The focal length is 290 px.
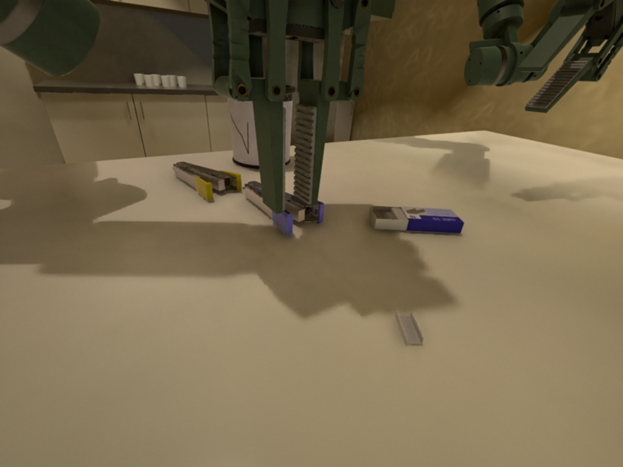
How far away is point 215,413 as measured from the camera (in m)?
0.118

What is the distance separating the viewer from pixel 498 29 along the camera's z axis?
0.585 metres

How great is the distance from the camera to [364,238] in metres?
0.248

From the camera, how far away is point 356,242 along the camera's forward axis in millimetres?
241

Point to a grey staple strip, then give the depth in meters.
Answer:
(407, 332), 0.160 meters

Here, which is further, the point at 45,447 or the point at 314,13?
the point at 314,13

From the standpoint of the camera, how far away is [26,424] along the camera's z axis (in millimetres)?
110

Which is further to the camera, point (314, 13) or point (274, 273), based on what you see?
point (274, 273)

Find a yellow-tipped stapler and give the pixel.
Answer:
[230,183]

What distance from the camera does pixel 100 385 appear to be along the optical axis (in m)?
0.124

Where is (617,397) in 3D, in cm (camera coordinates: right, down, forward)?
(14.3, 7.7, 13.5)

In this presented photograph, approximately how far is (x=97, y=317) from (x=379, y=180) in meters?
0.326

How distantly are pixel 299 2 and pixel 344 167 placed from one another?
0.909ft

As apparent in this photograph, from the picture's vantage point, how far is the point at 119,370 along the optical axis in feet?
0.429

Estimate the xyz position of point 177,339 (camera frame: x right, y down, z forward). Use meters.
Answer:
(-0.068, 0.054, 0.148)

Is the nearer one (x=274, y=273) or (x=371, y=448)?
(x=371, y=448)

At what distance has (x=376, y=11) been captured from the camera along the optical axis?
51.8cm

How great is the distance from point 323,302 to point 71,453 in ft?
0.407

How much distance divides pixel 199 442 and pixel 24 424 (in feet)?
0.221
